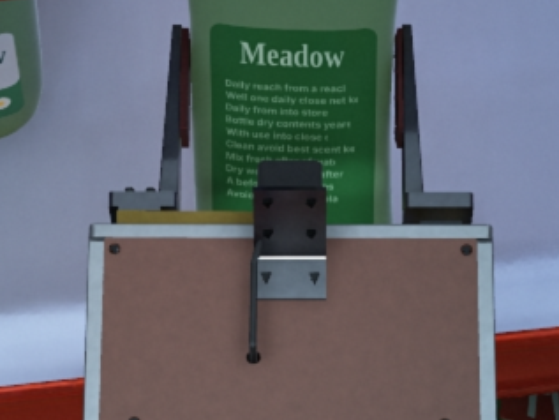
> Is pixel (358, 32) less than 3000 mm from the camera? Yes or no?
Yes
> How far off is pixel (210, 50) from whoever took this picture in mm? Tell me briefly.
Maybe 1182 mm.
> Give an estimate of the distance between pixel (358, 32) and pixel (244, 239). Measure in mm. Tell me briefly.
That's roughly 92 mm.
> What depth does the camera see pixel (358, 242) at in mm? Tell me briefly.
Its depth is about 1150 mm.
> In the actual world, pixel (228, 173) is how far from pixel (362, 13) in mm? Tell me briefly.
89 mm
